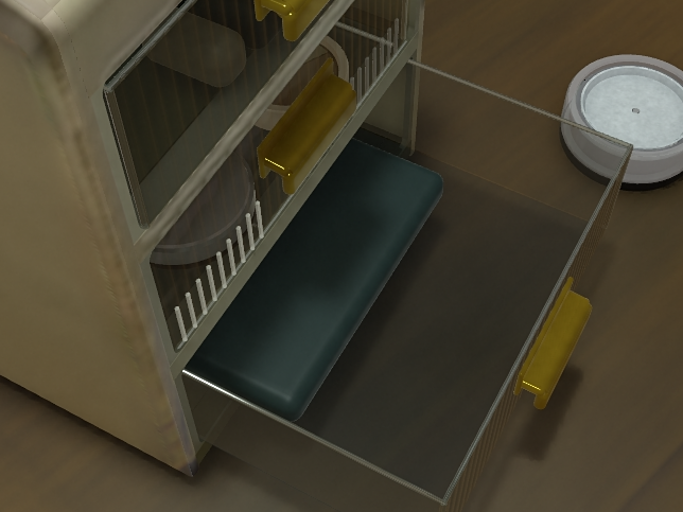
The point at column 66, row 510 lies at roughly 0.433m from the camera.
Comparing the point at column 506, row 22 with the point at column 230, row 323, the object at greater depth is the point at column 506, row 22.
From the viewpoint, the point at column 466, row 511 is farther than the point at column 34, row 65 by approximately 0.184m.
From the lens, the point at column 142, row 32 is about 0.265m away.
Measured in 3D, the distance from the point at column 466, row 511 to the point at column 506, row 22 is 0.294m.
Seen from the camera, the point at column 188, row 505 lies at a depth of 0.434m.
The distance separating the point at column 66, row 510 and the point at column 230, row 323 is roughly 0.101m.
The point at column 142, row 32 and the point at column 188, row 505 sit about 0.232m from each other.
